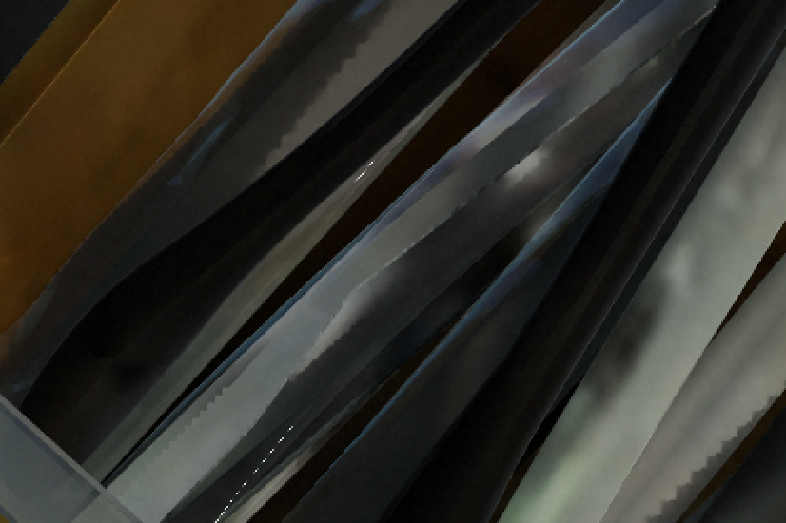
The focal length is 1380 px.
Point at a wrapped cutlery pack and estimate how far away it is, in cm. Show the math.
Pixel: (362, 303)
Edge pixels: (399, 197), (487, 289)
Span in pixels = √((487 - 399)² + (289 - 197)²) = 127 px
Actual span ≈ 2.4 cm
Distance = focal length · actual span / span in pixels = 1380 · 2.4 / 127 = 26.1 cm
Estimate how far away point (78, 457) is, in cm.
25.6
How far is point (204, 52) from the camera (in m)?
0.27
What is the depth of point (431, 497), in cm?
22.0
